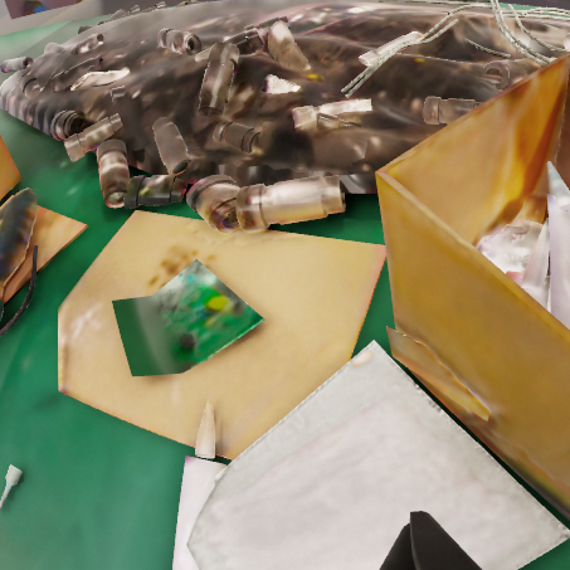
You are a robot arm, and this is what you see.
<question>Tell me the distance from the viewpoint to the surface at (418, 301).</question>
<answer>195 mm</answer>
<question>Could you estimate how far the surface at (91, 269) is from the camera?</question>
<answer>408 mm</answer>
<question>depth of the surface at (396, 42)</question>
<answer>406 mm</answer>
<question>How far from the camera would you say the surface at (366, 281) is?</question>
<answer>327 mm</answer>
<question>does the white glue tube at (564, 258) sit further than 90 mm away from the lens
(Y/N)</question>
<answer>Y</answer>
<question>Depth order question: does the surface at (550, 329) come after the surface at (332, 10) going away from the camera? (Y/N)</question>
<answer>N</answer>
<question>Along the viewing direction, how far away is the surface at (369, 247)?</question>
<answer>346 mm</answer>
